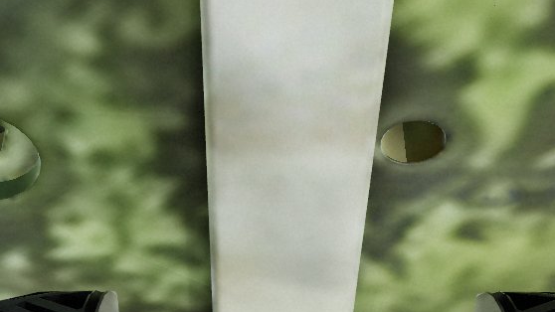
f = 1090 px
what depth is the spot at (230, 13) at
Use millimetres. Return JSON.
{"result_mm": 101}
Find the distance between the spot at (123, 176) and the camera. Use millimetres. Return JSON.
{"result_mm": 131}
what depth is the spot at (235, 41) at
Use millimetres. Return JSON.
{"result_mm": 103}
